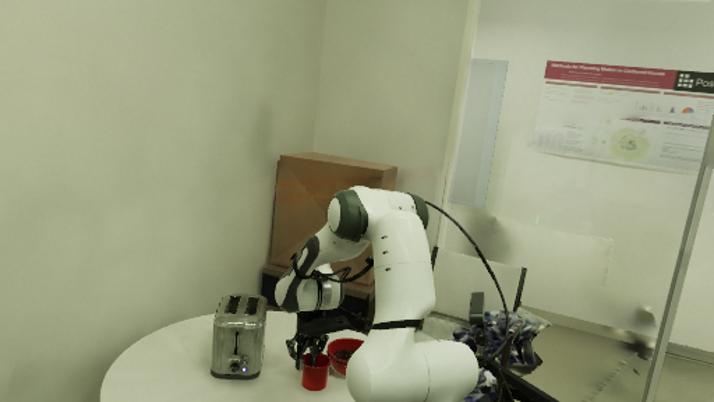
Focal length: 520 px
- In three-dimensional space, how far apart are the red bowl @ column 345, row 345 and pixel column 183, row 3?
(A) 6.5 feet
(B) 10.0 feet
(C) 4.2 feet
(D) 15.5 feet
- C
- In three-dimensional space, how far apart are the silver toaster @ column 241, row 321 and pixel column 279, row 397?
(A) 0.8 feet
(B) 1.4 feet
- A
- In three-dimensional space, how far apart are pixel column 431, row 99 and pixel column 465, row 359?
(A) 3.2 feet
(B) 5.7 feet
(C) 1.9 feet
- B
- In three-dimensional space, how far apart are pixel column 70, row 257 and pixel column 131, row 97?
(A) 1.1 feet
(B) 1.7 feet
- B
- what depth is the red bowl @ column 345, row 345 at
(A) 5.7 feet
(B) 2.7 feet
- A
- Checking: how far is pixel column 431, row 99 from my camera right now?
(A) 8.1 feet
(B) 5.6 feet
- A
